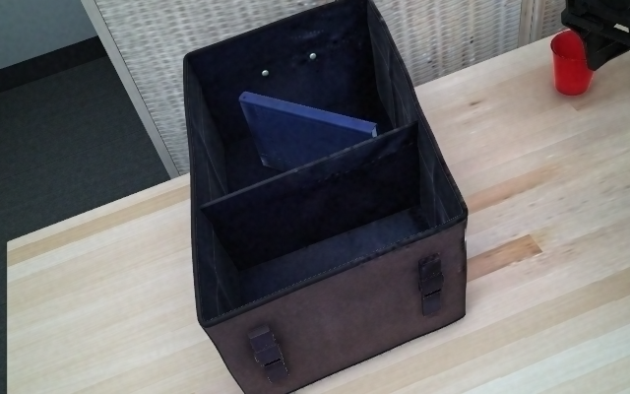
* **depth reading for the storage box seen at (334, 220):** 34 in
* **estimated depth of point (10, 370):** 34 in
* **point (246, 220) z distance from camera:** 31 in
* **point (256, 97) distance from viewpoint:** 36 in
* **point (216, 286) depth:** 28 in
* **straight-line distance point (174, 216) to the storage box seen at (334, 220):** 11 in
* **closest between point (174, 216) and point (594, 263):** point (594, 263)
* **point (460, 288) distance to camera:** 29 in
